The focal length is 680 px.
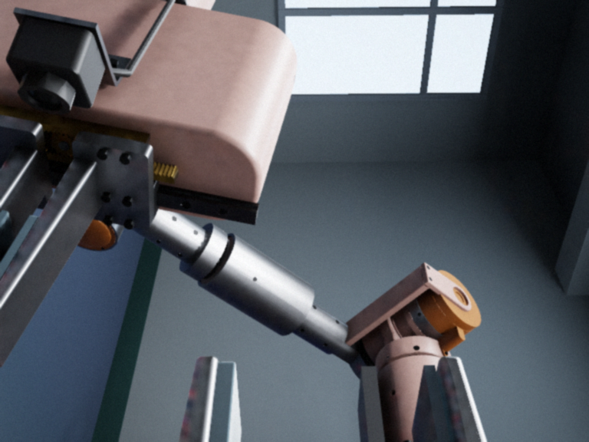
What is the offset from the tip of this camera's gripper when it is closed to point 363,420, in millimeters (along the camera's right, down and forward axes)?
(63, 169, 562)

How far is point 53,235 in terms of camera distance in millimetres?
218

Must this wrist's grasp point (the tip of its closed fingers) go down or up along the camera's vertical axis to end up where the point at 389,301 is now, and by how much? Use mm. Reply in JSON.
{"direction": "down", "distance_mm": 56}

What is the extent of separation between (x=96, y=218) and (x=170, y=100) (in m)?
0.054

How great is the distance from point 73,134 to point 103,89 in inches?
0.85

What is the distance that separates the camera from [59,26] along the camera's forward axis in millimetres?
219

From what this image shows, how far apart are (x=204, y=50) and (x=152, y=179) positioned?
64 millimetres

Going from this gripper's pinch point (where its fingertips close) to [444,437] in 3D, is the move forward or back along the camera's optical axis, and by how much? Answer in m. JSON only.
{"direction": "back", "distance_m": 0.018}

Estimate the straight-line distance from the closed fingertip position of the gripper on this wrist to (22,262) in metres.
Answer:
0.119

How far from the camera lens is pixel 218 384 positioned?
117mm

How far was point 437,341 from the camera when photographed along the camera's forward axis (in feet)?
2.411

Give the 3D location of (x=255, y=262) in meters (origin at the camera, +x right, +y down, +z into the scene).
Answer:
(-0.042, 0.043, 0.718)

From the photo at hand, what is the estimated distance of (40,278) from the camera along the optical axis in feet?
0.710

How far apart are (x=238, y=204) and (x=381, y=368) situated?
51.2cm

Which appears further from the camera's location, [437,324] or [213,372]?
[437,324]

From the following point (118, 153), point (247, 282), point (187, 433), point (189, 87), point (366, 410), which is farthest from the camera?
point (247, 282)

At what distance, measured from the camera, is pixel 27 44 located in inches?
8.51

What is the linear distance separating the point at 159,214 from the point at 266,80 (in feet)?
1.403

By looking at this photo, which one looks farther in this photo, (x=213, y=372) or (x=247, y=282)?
(x=247, y=282)

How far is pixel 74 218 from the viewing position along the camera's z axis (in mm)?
233

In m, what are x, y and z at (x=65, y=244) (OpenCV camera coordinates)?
(-0.077, 0.008, 0.230)

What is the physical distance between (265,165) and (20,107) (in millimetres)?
92

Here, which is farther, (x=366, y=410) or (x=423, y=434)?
(x=366, y=410)

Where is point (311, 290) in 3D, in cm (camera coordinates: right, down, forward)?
(1.9, 7.7, 75.6)

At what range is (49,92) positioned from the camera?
0.712 ft

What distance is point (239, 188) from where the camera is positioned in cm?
25.9

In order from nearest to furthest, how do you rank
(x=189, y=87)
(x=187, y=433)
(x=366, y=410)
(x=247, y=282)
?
(x=187, y=433), (x=189, y=87), (x=366, y=410), (x=247, y=282)
